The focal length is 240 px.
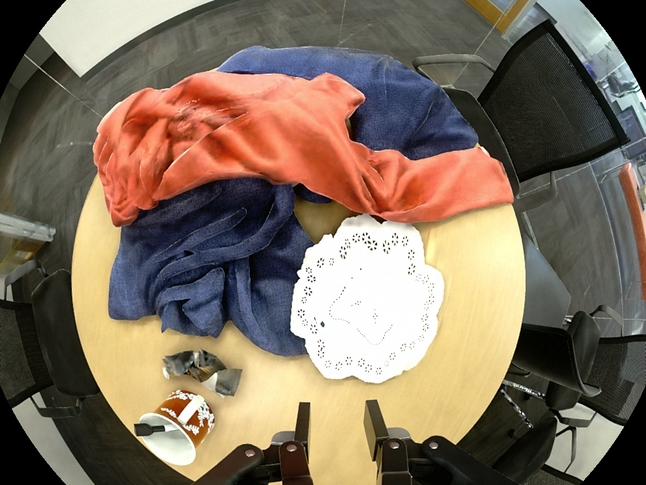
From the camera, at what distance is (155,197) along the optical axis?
0.880ft

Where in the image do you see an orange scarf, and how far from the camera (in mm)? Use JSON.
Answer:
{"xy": [202, 144], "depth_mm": 252}

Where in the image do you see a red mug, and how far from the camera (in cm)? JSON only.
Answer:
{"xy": [195, 426], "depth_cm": 23.6}

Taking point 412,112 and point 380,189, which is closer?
point 380,189

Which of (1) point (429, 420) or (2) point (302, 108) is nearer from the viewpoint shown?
(2) point (302, 108)

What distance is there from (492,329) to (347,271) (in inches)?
11.57

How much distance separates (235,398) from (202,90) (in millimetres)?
434

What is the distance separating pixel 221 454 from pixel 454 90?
1215 millimetres

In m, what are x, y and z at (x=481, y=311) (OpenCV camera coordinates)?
(0.272, 0.117, 0.345)

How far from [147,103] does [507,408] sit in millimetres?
2063

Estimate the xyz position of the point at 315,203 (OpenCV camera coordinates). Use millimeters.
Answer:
(-11, -56, 351)

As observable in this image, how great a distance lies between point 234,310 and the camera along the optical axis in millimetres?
306

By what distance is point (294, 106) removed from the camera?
26.6 centimetres

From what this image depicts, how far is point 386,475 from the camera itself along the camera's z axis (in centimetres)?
6.2

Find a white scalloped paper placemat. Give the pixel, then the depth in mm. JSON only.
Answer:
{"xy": [381, 279], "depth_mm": 325}

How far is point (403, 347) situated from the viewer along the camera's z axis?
325 millimetres

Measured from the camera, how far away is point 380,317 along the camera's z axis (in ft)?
1.051

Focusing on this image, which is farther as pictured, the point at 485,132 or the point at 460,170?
the point at 485,132

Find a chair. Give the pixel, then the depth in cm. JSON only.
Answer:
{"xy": [513, 109], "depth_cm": 58.6}

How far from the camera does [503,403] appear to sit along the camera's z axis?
0.993 meters

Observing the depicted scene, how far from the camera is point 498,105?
0.640 m
